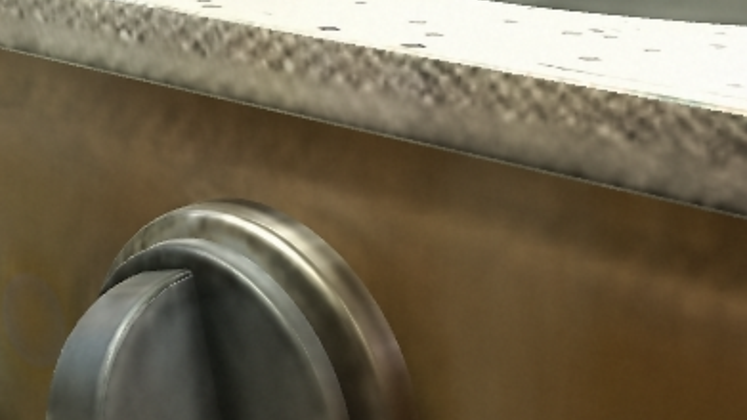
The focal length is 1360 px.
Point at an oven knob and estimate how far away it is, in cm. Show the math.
Position in the image: (182, 327)
Edge pixels: (48, 399), (343, 399)
Size in pixels = 343 - 48 = 295 px
True size ≈ 3.7 cm
Depth = focal length × true size / size in pixels = 1360 × 3.7 / 295 = 17.1 cm
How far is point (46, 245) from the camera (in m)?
0.224
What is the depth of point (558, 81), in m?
0.158
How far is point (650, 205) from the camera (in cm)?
15.6
